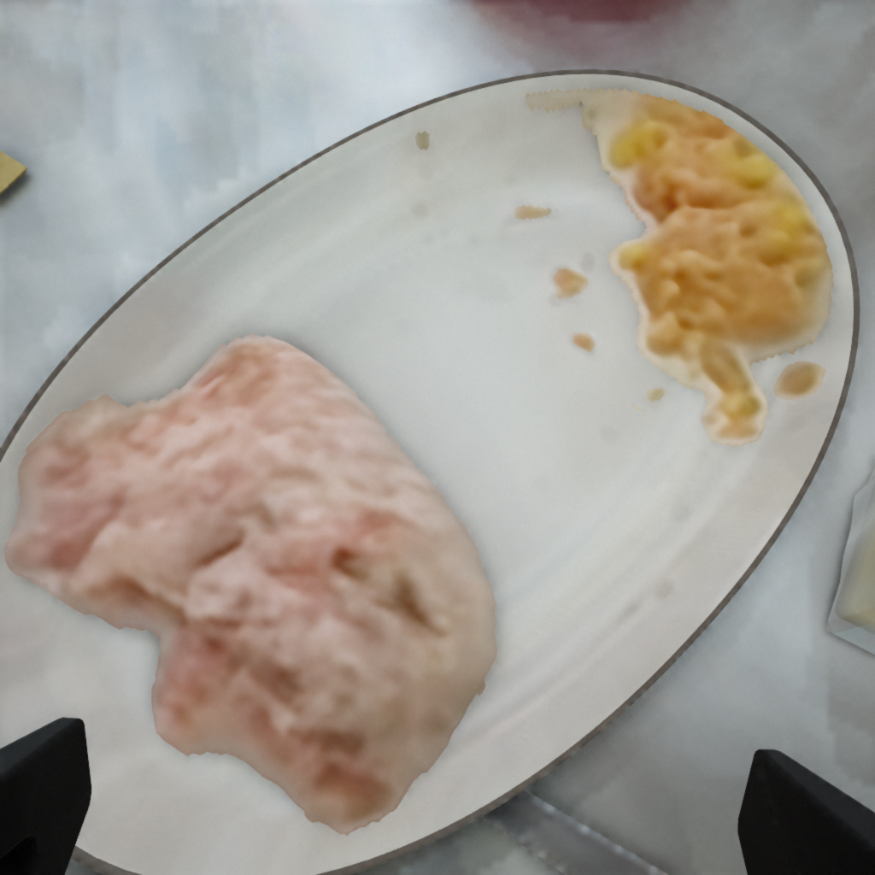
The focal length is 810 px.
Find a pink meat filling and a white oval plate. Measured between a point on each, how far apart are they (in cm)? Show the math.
Pink meat filling: at (311, 540), depth ≈ 23.0 cm
White oval plate: at (544, 373), depth ≈ 27.8 cm
Gap in the image plane ≈ 8.9 cm
Depth gap = 27.8 - 23.0 = 4.8 cm
Total distance = sqrt(gap in the image plane^2 + depth gap^2) = sqrt(8.9^2 + 4.8^2) = 10.1 cm
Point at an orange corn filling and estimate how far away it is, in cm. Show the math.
Location: (700, 308)
Edges: (621, 276), (801, 194)
Size in pixels = sqrt((801 - 621)^2 + (276 - 194)^2) = 198 px
Actual size ≈ 6.9 cm
Depth = focal length * actual size / size in pixels = 810 * 6.9 / 198 = 28.2 cm
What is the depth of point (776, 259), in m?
0.283
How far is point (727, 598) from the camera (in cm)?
23.2
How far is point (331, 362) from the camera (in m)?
0.274
